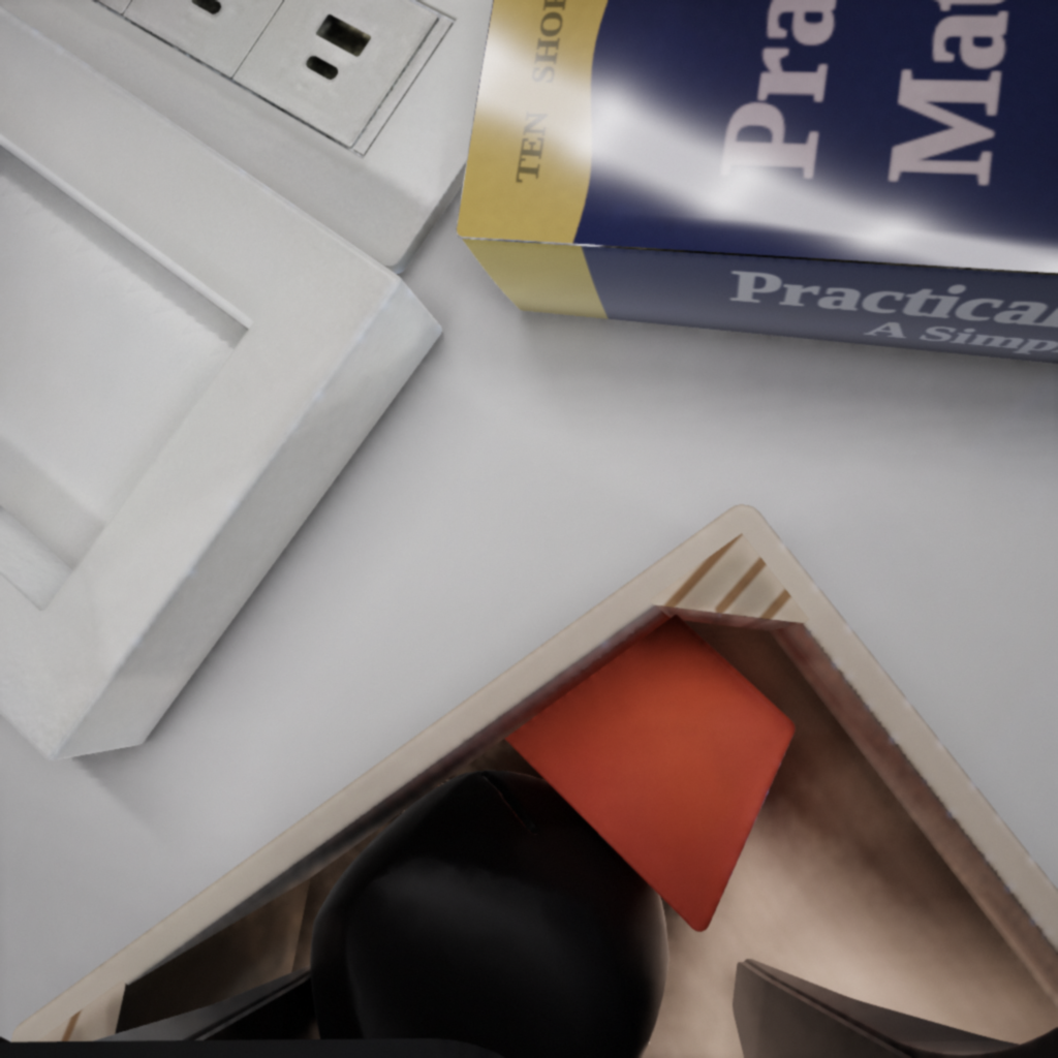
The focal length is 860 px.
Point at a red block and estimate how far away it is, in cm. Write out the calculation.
Location: (676, 705)
Endpoints: (593, 674), (750, 832)
Size in pixels = √((750 − 593)² + (832 − 674)²) = 223 px
Physical size ≈ 3.2 cm
Depth = focal length × physical size / size in pixels = 860 × 3.2 / 223 = 12.3 cm
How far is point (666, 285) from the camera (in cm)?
15.7
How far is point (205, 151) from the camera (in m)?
0.176
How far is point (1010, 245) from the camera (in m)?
0.131
